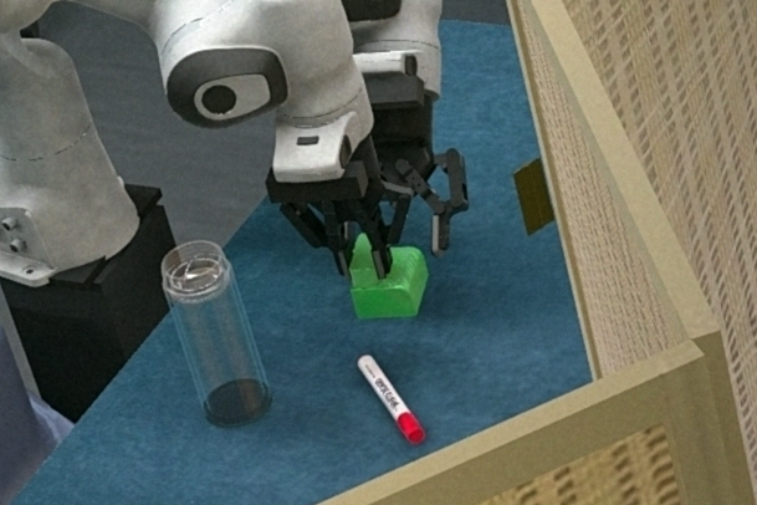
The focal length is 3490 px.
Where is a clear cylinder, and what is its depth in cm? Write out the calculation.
Pixel: (228, 328)
Endpoints: (186, 242), (245, 425)
Size in the image = √((245 - 186)² + (425 - 242)²) = 192 px
Actual size ≈ 19.7 cm
Distance = focal length · actual size / size in the image = 3490 · 19.7 / 192 = 358.1 cm
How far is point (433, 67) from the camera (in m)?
3.43
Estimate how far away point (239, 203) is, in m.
5.11
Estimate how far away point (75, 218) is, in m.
3.73
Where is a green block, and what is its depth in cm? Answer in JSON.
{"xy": [412, 270], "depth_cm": 339.9}
